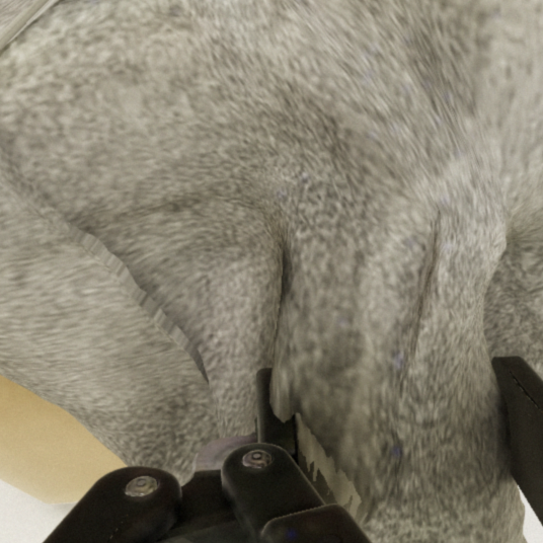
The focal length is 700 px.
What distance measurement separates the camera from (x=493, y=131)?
13.1 cm

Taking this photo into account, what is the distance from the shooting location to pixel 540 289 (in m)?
0.174

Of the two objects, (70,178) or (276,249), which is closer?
(70,178)

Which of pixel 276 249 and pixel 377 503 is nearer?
pixel 377 503

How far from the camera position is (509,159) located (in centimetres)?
13.3

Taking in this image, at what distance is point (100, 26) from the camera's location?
137 mm

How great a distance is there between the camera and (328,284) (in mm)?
141

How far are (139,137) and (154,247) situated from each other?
0.032 m

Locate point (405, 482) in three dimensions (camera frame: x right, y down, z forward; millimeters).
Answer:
(26, 41, 139)

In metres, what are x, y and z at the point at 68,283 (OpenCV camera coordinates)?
(-0.046, 0.003, 0.160)

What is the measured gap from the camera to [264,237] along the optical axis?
6.59 inches

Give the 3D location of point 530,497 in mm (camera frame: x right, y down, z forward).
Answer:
(52, 45, 142)

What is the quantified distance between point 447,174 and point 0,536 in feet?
1.304

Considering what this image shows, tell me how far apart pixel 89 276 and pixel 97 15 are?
0.187 ft

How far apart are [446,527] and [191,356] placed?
0.247 ft

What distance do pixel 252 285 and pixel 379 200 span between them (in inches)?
1.93

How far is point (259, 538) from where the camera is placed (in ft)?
0.320

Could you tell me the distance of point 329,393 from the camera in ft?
0.451

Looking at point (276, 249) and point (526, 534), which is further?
point (526, 534)

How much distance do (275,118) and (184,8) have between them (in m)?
0.029

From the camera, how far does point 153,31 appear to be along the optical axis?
13.9 cm

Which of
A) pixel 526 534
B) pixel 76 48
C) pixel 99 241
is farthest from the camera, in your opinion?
pixel 526 534

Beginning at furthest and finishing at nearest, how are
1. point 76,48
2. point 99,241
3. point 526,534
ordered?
1. point 526,534
2. point 99,241
3. point 76,48
